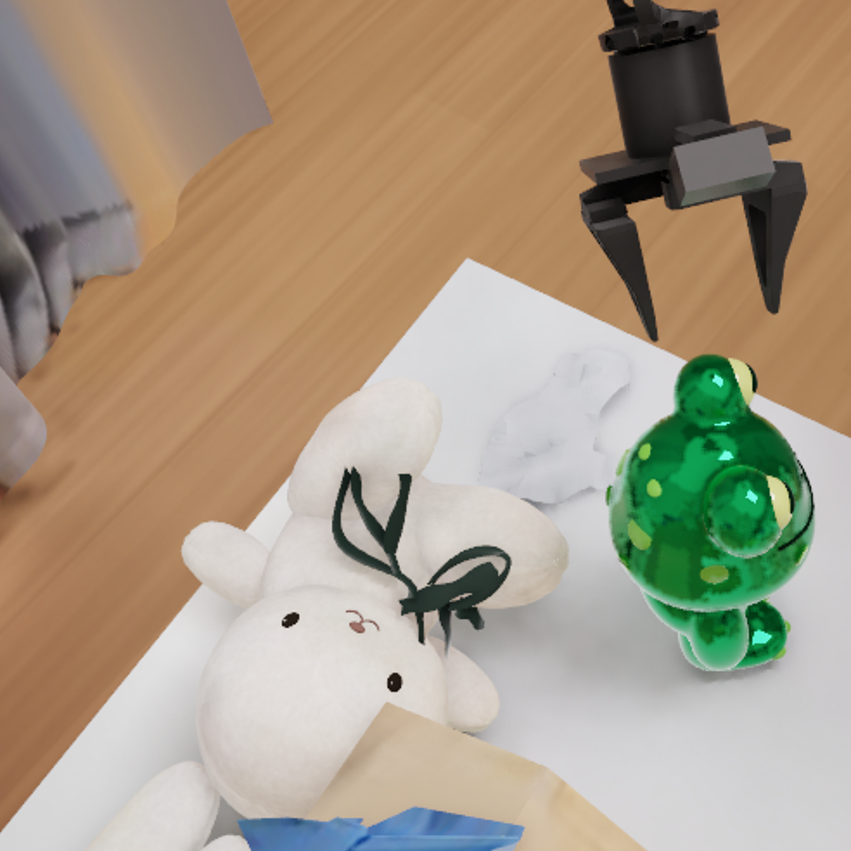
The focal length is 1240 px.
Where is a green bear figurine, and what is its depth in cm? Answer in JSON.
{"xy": [704, 495], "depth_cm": 65.2}
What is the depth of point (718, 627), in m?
0.74
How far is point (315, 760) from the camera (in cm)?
72.0
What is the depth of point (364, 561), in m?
0.80
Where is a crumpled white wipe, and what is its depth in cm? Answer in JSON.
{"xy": [552, 459], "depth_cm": 94.4}
